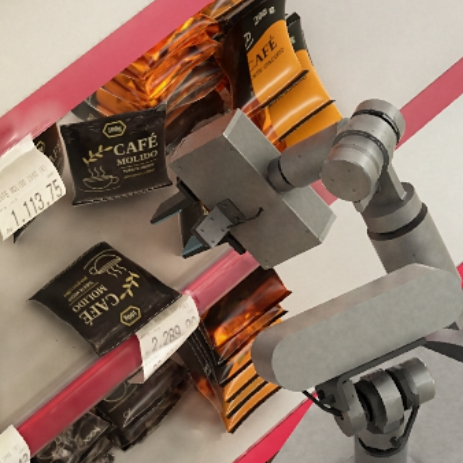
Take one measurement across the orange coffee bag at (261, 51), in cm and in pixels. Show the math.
True size ≈ 8.0 cm
Opposite edges: (220, 66), (290, 42)
Size in pixels = √((290 − 220)² + (66 − 42)²) = 74 px
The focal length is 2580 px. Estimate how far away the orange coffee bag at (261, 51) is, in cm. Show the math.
Depth = focal length × true size ÷ size in pixels = 2580 × 8.0 ÷ 74 = 278.9 cm
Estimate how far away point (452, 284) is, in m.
1.86
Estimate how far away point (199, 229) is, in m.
2.56
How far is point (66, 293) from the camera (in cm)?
270.6
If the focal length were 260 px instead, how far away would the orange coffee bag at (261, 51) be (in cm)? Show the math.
Depth = focal length × true size ÷ size in pixels = 260 × 8.0 ÷ 74 = 28.1 cm
